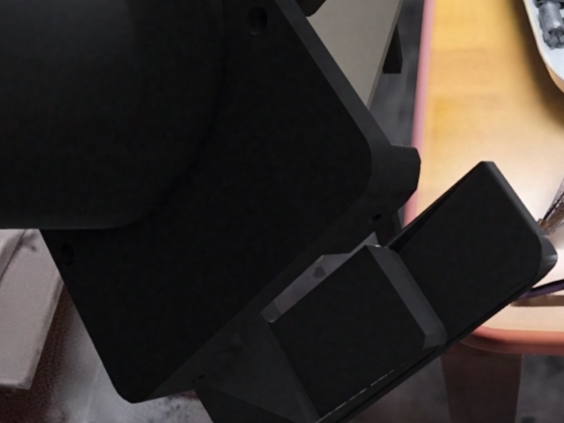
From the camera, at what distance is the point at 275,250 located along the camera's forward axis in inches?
4.56

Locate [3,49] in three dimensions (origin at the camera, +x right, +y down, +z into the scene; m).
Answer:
(-0.032, -0.018, 0.095)

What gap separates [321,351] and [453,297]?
0.082 feet

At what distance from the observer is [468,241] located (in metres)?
0.128

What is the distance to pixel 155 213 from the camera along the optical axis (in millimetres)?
132

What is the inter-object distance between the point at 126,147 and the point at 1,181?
0.018 metres

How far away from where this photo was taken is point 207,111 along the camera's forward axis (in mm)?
123

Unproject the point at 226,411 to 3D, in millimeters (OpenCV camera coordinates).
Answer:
(-10, 36, 143)

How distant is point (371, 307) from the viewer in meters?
0.132

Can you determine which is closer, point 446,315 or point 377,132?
point 377,132

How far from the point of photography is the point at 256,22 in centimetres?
12.1

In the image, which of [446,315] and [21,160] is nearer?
[21,160]

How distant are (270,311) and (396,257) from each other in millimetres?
28

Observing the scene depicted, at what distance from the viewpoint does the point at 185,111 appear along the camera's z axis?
0.120m

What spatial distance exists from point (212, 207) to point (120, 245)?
2.2cm

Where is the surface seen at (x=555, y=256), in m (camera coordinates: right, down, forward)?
(0.043, 0.007, 0.124)

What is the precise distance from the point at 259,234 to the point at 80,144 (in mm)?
28

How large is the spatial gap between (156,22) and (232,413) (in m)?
0.069

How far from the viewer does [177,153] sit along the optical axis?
122mm

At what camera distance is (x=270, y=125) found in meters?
0.117
